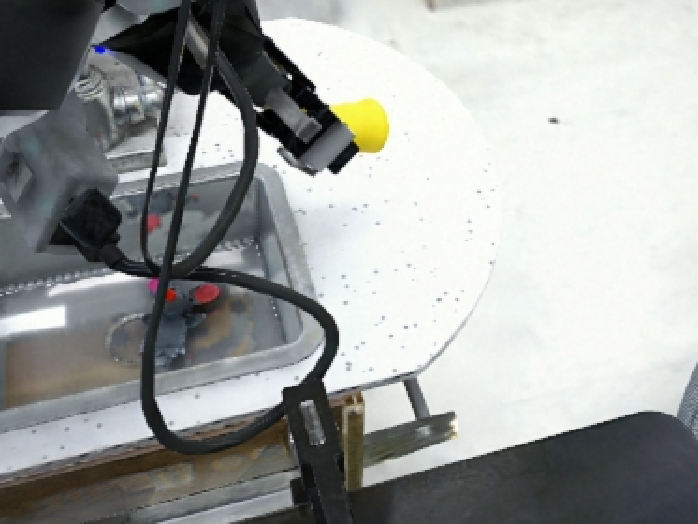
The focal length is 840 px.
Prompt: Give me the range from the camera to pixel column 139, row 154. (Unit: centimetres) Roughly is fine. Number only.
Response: 64

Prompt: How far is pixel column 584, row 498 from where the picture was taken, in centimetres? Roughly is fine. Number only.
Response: 34

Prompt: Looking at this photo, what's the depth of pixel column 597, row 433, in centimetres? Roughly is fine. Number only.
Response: 36

